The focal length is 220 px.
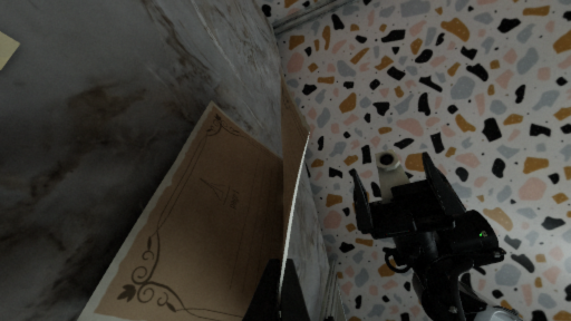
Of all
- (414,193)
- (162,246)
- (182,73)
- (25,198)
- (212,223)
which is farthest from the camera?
(414,193)

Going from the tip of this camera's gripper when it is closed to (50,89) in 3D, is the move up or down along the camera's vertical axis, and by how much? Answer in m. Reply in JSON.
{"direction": "up", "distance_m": 0.085}

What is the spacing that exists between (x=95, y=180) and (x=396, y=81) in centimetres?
67.4

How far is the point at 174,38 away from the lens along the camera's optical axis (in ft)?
0.704

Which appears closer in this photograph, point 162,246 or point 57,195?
point 57,195

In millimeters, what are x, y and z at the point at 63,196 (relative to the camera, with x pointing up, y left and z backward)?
(-18, 113, -110)

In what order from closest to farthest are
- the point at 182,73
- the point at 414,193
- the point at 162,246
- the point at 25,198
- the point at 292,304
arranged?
the point at 292,304, the point at 25,198, the point at 162,246, the point at 182,73, the point at 414,193

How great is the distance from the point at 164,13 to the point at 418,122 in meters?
0.622

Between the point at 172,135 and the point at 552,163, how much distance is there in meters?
0.828

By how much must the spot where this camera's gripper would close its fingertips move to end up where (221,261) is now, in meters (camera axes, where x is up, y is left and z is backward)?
(-0.024, 0.043, -0.056)

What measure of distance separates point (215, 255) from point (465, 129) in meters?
0.688

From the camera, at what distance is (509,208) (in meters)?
0.558

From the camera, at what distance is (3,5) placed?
0.105 m

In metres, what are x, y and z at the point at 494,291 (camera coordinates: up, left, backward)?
(-0.347, -0.555, -0.573)

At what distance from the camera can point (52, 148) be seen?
4.34 inches

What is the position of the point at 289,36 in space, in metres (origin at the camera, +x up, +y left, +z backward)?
(0.382, -0.012, -0.665)

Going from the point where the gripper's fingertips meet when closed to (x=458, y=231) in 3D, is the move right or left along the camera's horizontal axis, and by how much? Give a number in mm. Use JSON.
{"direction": "right", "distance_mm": 254}

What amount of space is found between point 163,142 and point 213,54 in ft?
0.523

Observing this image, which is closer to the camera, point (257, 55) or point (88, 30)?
point (88, 30)

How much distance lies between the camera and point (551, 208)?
0.535 metres

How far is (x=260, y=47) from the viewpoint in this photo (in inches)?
18.21

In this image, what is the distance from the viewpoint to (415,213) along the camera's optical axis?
302mm

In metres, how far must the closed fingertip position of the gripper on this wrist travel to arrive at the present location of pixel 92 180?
0.117

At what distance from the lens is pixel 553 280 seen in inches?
21.26

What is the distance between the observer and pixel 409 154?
0.608m

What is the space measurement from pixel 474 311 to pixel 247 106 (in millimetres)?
426

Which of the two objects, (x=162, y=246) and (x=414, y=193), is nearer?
(x=162, y=246)
